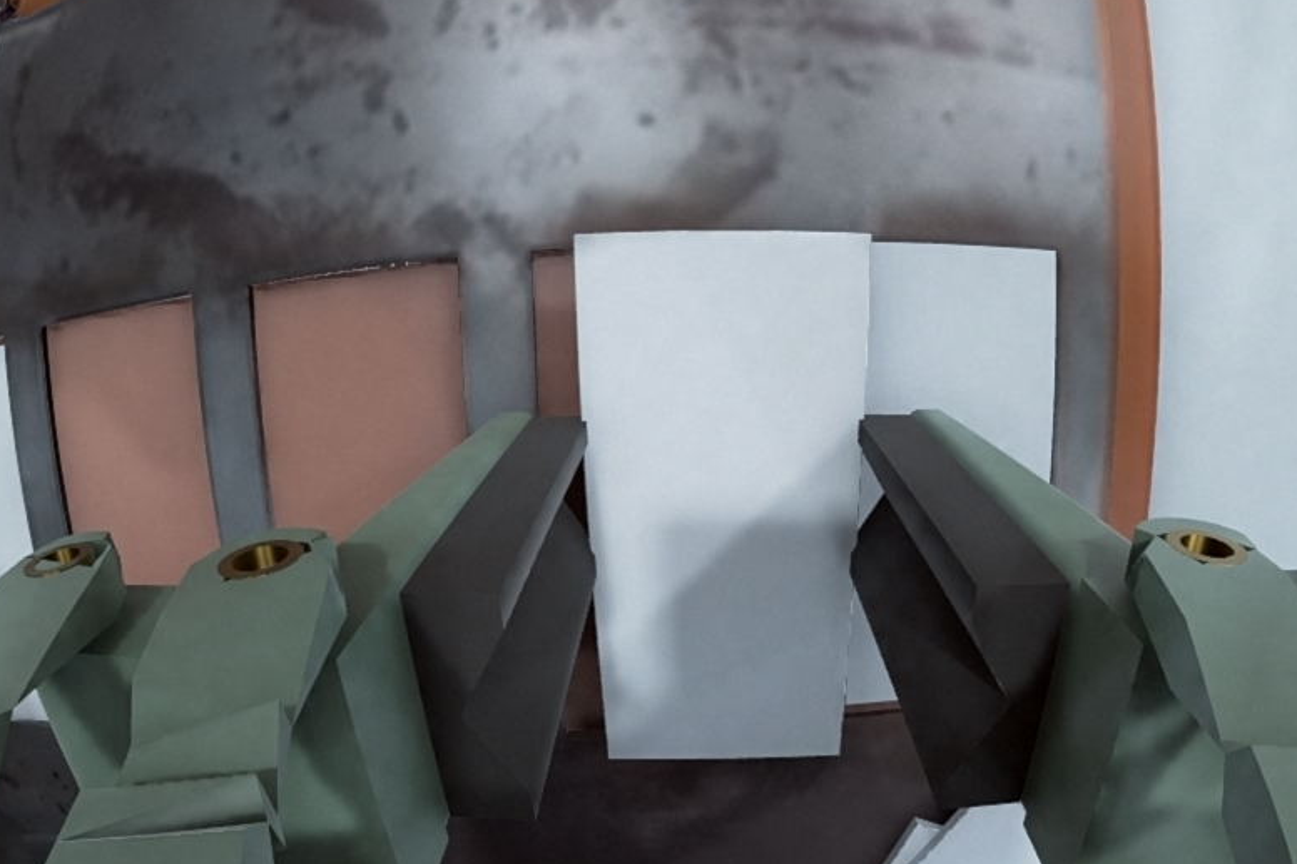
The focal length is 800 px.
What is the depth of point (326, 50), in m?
0.095
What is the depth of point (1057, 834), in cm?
5.5
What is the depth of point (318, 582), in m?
0.042
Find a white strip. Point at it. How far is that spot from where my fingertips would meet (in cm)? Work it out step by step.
Where the fingertips would meet: pixel (722, 493), depth: about 10.4 cm
White strip: pixel (762, 345), depth: about 9.4 cm
Ahead = object depth - fingertip depth = 9.4 - 10.4 = -1.0 cm
Right of the fingertips: about 0.5 cm
Down from the fingertips: about -1.7 cm
Total distance = sqrt(ahead^2 + right^2 + down^2) = sqrt((-1.0)^2 + 0.5^2 + (-1.7)^2) = 2.0 cm
